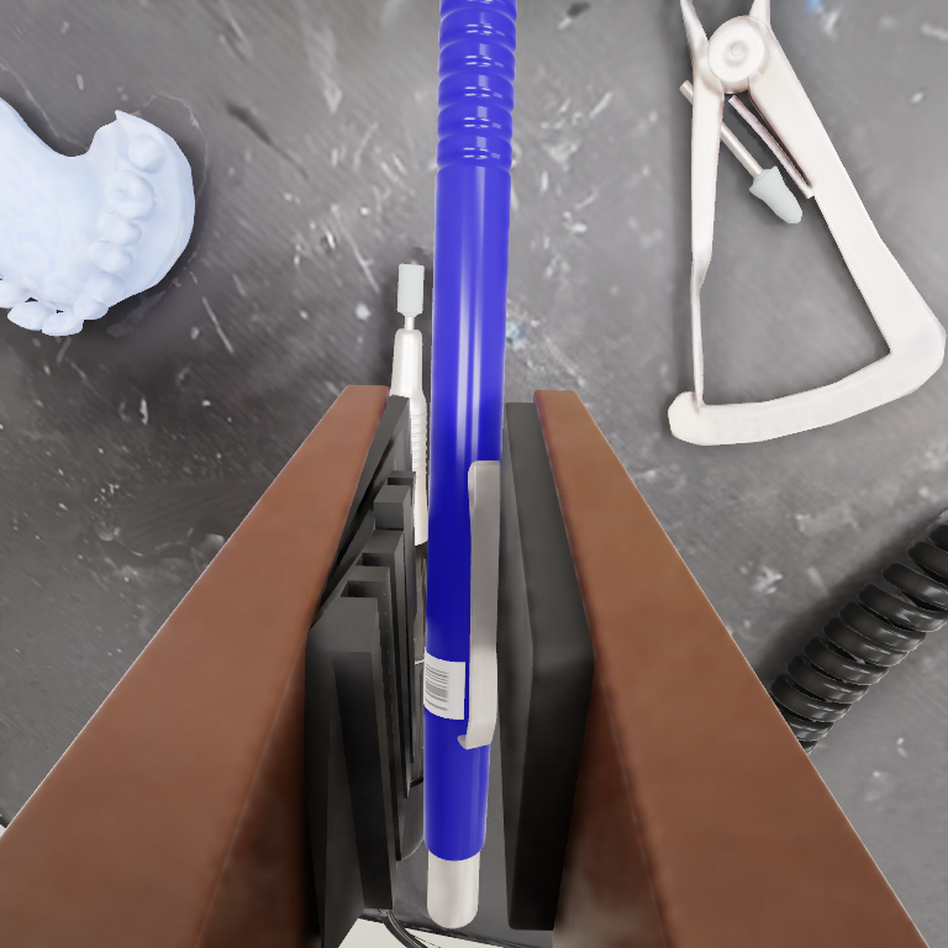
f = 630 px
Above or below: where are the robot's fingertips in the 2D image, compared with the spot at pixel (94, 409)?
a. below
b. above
a
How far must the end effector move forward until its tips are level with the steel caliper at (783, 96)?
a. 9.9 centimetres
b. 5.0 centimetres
a
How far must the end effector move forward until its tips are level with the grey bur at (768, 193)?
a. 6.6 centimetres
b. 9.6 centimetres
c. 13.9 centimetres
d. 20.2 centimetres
b
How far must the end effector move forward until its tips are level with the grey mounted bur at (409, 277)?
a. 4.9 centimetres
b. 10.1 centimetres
b
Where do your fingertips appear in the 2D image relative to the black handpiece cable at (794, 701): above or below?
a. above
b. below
a
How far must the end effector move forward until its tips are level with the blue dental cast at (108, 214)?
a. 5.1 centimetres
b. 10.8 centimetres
b
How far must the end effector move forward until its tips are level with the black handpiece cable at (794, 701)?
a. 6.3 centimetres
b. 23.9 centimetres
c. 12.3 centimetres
a
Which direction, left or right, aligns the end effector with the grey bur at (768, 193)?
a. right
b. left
a
